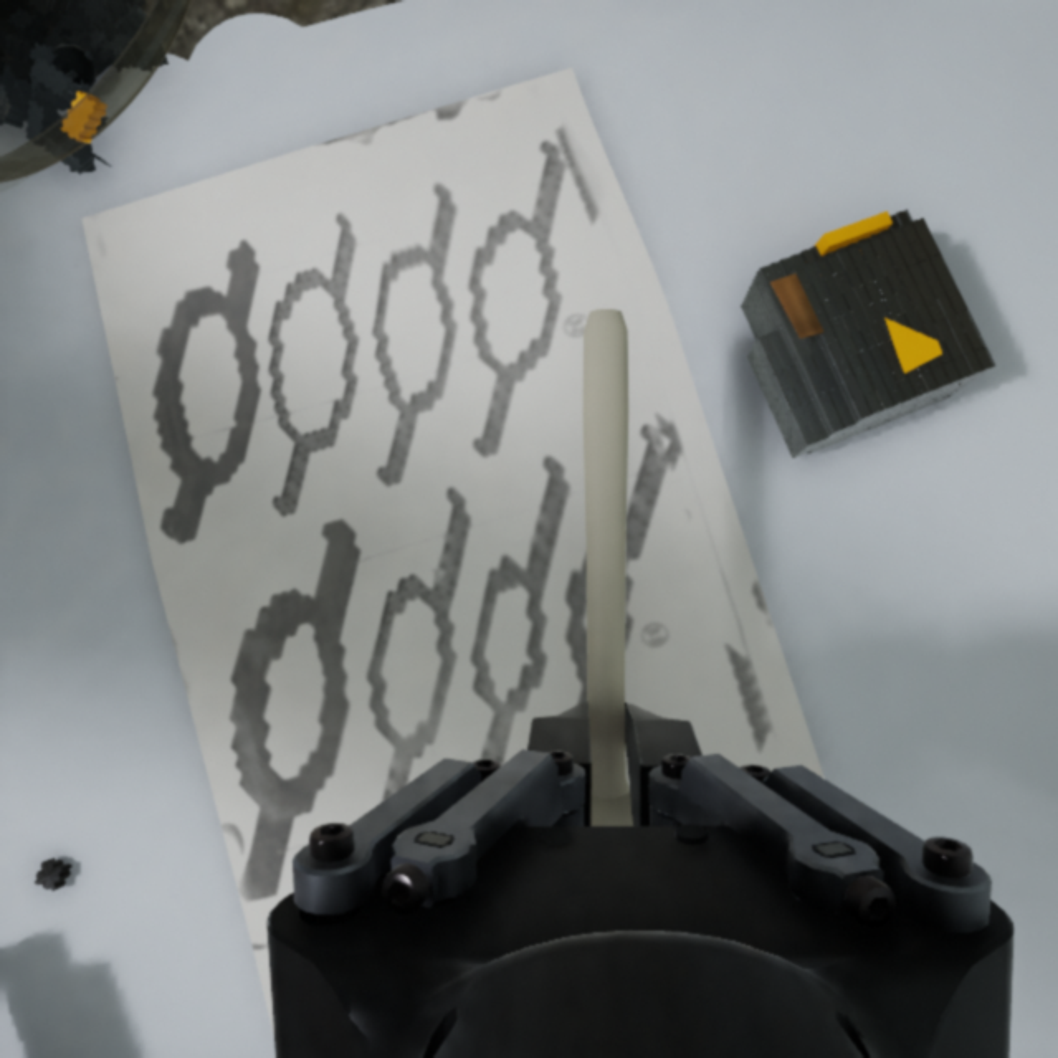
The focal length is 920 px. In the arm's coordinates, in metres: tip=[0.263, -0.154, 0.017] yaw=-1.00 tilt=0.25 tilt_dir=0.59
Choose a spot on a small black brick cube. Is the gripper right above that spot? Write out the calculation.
Small black brick cube: at (809, 280)
Going straight down, the gripper lands at: (601, 697)
Gap right in the picture ≈ 0.061 m
Gap up in the picture ≈ 0.125 m
Picture right, in the arm's axes = (cos(yaw), sin(yaw)) = (cos(-1.00), sin(-1.00)) = (0.540, -0.841)
Picture up, in the arm's axes = (-sin(yaw), cos(yaw)) = (0.841, 0.540)
Move = gap right × picture right + gap up × picture up = 0.061 × (0.540, -0.841) + 0.125 × (0.841, 0.540) = (0.138, 0.016) m
Target = tip + move = (0.263, -0.154) + (0.138, 0.016) = (0.401, -0.138) m
Distance to move = √(0.138² + 0.016²) = 0.139 m
Lined up (within 0.02 m)? 0.139 ≥ 0.02, so no
